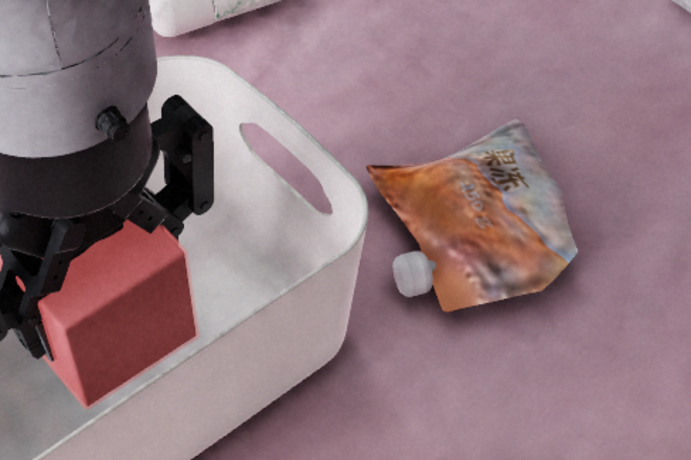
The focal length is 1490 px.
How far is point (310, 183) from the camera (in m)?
0.848
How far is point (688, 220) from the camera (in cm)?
80.7
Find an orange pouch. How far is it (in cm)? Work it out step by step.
Position in the image: (472, 205)
Opposite edges: (416, 240), (562, 194)
Apparent size = sqrt((562 - 416)^2 + (240 - 194)^2) = 153 px
Real size: about 8.0 cm
Distance = focal length * real size / apparent size = 1490 * 8.0 / 153 = 77.9 cm
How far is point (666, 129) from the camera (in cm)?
84.4
